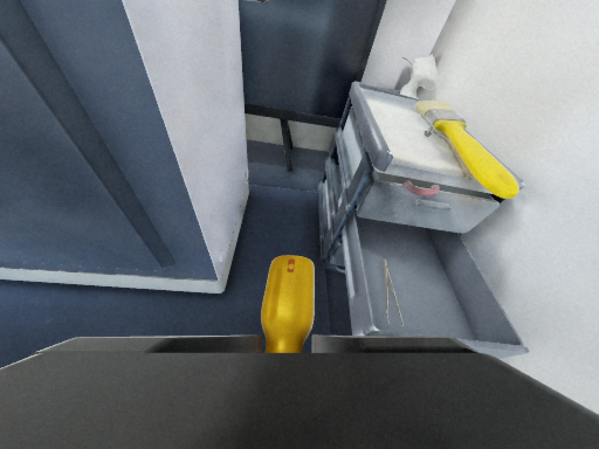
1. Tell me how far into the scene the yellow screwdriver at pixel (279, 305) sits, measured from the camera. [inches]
3.9 inches
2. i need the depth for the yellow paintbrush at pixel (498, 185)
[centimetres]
14.0 centimetres
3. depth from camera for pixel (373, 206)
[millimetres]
191 millimetres
